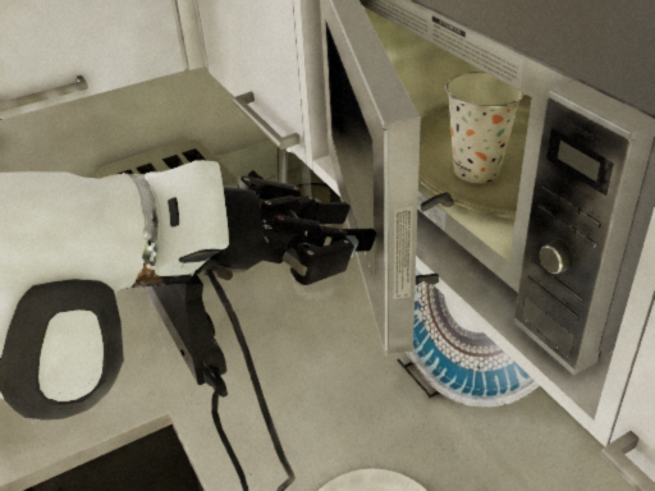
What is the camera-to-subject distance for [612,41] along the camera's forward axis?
642 mm

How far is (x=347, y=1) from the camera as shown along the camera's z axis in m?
0.759

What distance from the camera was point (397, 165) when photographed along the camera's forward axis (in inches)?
22.75

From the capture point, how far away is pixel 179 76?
1693 millimetres

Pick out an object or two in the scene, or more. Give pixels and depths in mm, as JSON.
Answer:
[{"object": "patterned paper cup", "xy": [475, 116], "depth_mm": 803}, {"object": "cabinet door", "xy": [260, 81], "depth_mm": 1112}]

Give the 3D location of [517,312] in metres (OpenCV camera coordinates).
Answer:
(0.193, 0.068, 0.728)

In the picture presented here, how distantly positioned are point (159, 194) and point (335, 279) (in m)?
1.108

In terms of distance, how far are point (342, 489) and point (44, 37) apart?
899 mm

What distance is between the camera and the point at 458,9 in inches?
28.44

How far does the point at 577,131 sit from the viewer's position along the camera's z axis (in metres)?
0.566

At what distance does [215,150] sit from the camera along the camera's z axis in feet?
6.066

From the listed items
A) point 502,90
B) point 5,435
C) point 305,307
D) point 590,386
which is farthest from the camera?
point 305,307

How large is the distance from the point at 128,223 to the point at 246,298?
1081 mm

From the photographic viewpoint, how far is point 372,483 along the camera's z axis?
1.187 m

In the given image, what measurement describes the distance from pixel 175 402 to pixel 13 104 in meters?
0.606

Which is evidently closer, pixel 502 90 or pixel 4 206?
pixel 4 206

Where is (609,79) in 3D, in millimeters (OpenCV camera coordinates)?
(230, -135, 583)

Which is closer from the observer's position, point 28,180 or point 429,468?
point 28,180
